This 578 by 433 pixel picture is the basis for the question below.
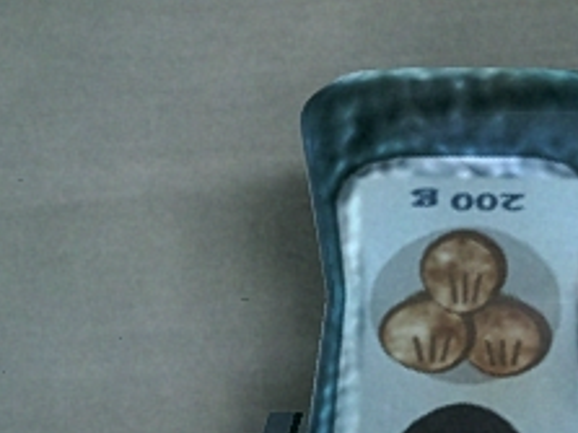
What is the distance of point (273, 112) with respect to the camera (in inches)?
8.86

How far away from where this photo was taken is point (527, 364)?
0.147 m

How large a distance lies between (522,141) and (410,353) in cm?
4.2

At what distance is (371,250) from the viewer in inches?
6.10

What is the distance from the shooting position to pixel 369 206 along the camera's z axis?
15.5 cm

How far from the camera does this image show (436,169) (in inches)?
6.00

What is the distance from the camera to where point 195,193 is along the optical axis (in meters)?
0.226

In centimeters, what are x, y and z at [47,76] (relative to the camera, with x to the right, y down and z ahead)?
(-5.8, -3.4, 23.5)

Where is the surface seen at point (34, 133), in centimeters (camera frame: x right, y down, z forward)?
(-6.1, -2.0, 23.4)

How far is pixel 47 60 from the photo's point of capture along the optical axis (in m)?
0.236

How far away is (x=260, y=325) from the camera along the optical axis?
0.720ft

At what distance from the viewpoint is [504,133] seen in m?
0.150

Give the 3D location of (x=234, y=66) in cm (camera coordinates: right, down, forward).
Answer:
(-1.2, -3.7, 22.8)
